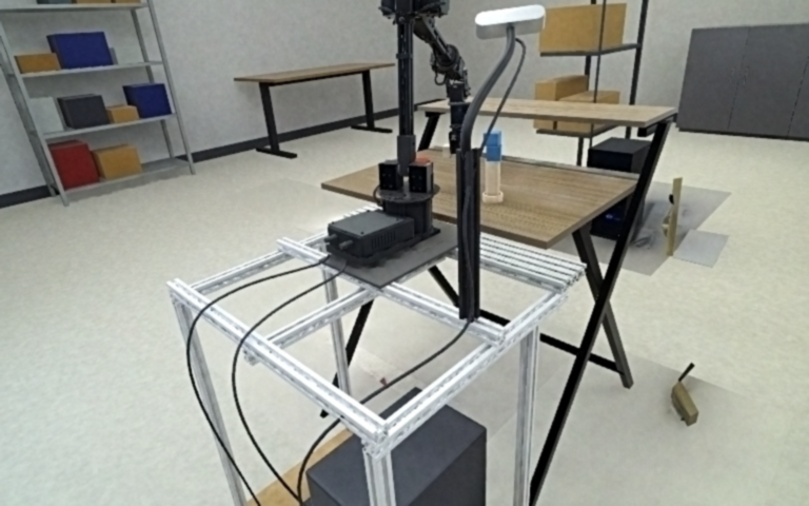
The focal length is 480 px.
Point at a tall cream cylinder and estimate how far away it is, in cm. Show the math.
Location: (491, 179)
Endpoints: (492, 161), (492, 195)
Size in pixels = 195 − 161 = 34 px
Physical size ≈ 7.2 cm
Distance from the camera = focal length × physical size ÷ size in pixels = 480 × 7.2 ÷ 34 = 101.6 cm
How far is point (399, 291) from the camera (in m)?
0.713
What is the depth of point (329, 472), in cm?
72.3
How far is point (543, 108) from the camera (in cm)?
126.2
